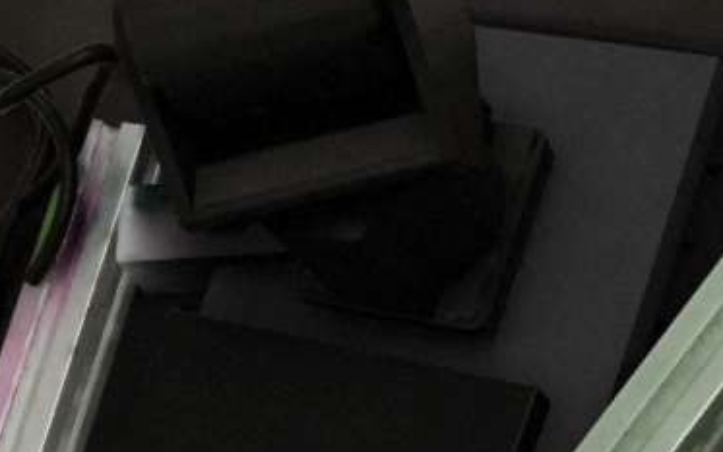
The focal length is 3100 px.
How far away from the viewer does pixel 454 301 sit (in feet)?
2.943

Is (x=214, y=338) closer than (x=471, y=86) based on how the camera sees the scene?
No

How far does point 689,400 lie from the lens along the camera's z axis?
2.829ft

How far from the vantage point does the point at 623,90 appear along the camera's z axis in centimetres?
92.5

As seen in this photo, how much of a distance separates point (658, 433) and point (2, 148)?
0.940ft

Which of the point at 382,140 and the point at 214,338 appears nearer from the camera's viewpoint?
the point at 382,140

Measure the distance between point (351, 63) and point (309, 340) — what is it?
0.418ft

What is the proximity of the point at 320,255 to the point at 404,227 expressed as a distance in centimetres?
2.6

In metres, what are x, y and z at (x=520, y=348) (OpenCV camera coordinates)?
(0.046, 0.035, 0.903)

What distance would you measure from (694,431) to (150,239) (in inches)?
7.66

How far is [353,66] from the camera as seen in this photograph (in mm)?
820

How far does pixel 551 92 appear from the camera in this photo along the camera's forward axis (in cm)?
93.4

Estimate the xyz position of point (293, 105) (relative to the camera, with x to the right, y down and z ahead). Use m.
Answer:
(-0.019, -0.034, 0.872)

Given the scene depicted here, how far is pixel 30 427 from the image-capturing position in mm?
949

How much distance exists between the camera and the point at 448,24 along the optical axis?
0.844 m

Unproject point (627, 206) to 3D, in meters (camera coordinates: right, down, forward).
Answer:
(0.077, -0.006, 0.908)

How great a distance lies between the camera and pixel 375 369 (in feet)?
2.974

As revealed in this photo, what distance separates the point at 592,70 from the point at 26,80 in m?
0.169

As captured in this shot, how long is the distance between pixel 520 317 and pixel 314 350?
0.203 ft

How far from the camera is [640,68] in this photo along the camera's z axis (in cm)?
92.5
